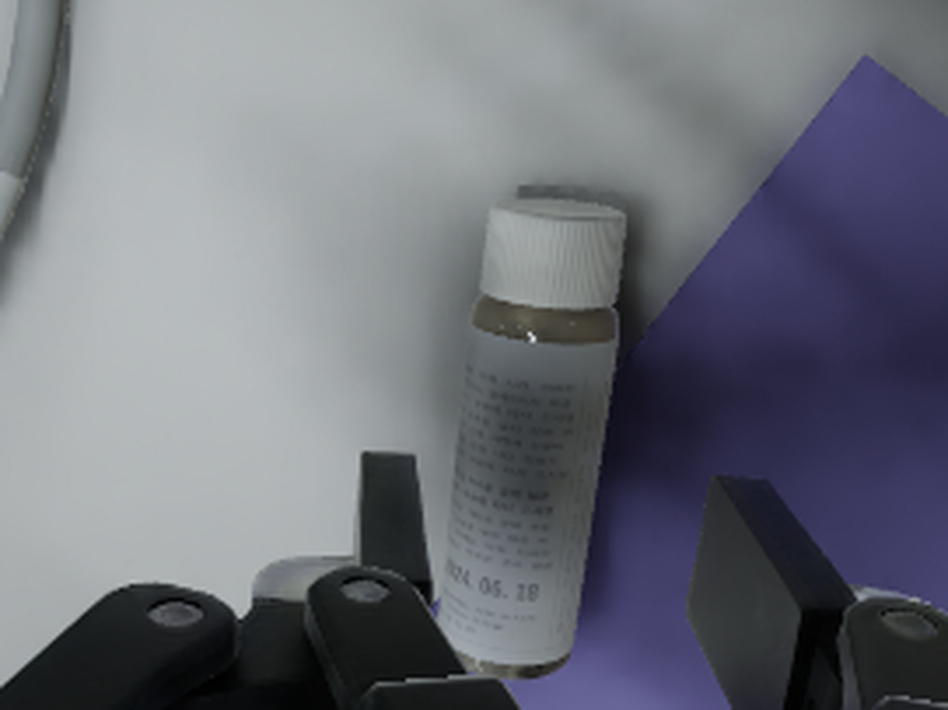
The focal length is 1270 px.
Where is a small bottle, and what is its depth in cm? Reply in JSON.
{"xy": [526, 348], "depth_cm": 19.3}
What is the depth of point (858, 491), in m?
0.22
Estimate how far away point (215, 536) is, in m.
0.23
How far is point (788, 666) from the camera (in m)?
0.14
